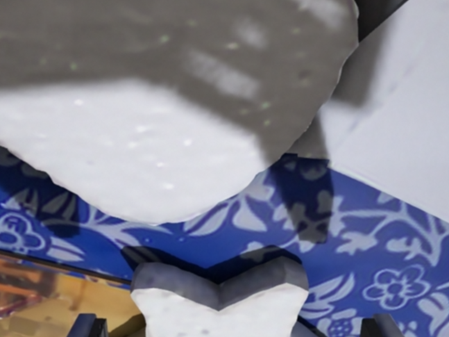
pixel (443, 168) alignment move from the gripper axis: Right: 0.060 m, up: 0.041 m
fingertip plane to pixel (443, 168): 0.019 m
